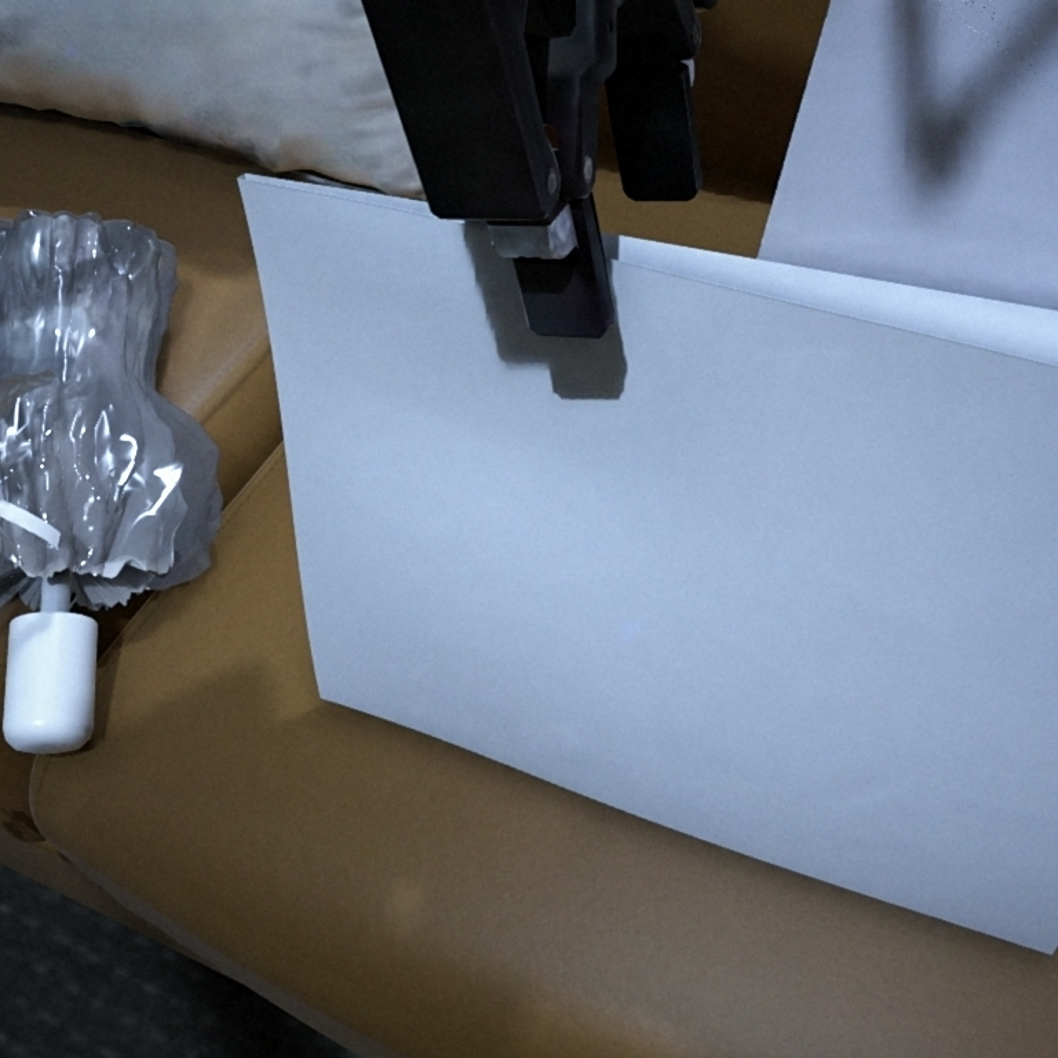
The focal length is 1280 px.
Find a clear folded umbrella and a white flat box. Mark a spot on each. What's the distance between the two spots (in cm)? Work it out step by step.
Clear folded umbrella: pixel (51, 513), depth ≈ 54.1 cm
White flat box: pixel (922, 722), depth ≈ 38.3 cm
Difference across the image ≈ 32.6 cm
Depth difference = 54.1 - 38.3 = 15.8 cm
Total distance = √(difference across the image² + depth difference²) = √(32.6² + 15.8²) = 36.2 cm
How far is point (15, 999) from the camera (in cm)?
95.0
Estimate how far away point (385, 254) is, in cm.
37.4
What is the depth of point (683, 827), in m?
0.469
